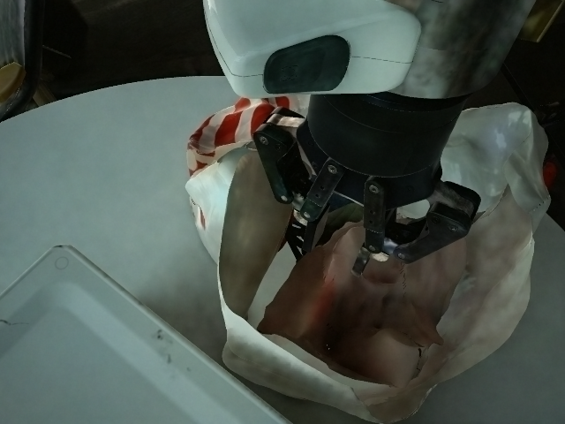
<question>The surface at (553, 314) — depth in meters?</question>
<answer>0.512 m.</answer>
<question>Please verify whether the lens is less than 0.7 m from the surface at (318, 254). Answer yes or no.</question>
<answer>Yes.</answer>
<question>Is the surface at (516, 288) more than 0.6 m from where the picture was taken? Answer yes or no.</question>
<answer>No.</answer>
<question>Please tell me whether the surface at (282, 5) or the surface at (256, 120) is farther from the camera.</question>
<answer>The surface at (256, 120).</answer>
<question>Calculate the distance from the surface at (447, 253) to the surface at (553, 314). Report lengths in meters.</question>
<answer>0.134 m.</answer>
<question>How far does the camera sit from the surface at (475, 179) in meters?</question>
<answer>0.458 m.</answer>
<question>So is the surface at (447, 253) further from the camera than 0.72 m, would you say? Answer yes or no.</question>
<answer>No.</answer>
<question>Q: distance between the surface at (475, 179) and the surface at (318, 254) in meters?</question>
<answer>0.159 m.</answer>
